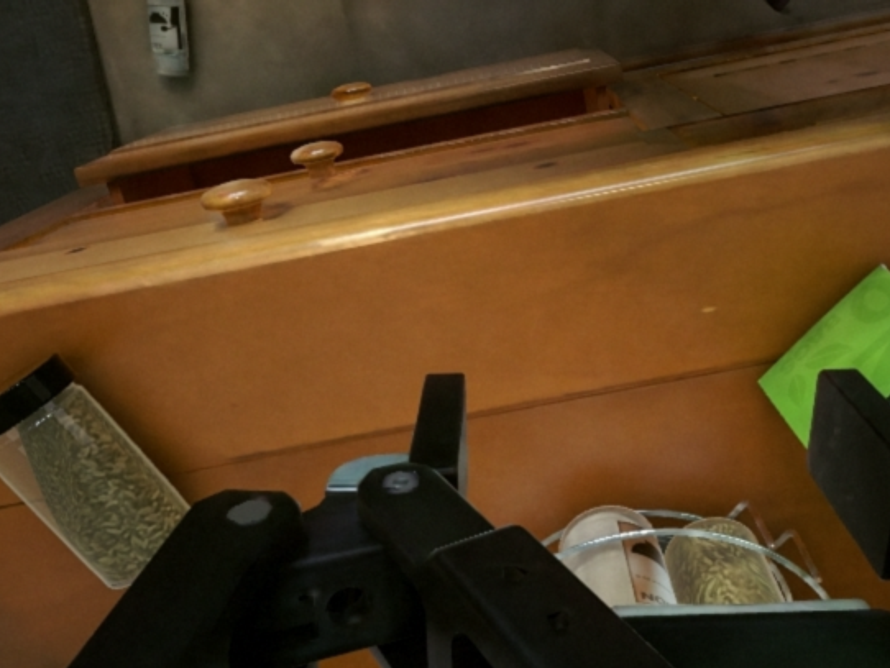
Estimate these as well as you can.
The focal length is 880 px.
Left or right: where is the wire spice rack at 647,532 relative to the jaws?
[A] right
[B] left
[A] right

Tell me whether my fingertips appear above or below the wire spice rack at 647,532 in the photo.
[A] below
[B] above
[B] above

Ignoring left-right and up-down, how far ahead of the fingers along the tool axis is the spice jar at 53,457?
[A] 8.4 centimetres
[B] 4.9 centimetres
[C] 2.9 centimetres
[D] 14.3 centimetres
[D] 14.3 centimetres

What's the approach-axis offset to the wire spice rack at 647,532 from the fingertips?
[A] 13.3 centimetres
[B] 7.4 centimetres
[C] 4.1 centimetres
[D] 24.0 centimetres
[A] 13.3 centimetres

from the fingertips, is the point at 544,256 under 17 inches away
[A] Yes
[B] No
[A] Yes

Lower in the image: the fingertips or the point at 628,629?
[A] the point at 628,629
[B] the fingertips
[A] the point at 628,629

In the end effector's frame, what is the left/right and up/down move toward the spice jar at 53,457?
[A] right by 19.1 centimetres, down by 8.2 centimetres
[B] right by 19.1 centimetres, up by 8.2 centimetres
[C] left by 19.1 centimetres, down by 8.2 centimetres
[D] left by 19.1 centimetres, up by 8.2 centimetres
[C] left by 19.1 centimetres, down by 8.2 centimetres

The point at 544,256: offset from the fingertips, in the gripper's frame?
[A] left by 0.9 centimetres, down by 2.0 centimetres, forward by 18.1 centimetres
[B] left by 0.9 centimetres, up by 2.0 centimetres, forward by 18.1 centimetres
[A] left by 0.9 centimetres, down by 2.0 centimetres, forward by 18.1 centimetres

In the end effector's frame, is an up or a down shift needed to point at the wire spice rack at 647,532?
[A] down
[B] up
[A] down

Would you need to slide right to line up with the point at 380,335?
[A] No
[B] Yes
[A] No

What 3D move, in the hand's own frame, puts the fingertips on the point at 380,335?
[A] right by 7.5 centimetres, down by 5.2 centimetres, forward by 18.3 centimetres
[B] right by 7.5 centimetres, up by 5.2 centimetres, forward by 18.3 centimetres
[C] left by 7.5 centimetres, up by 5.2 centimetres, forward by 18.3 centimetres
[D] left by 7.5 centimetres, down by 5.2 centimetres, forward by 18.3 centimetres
[D] left by 7.5 centimetres, down by 5.2 centimetres, forward by 18.3 centimetres

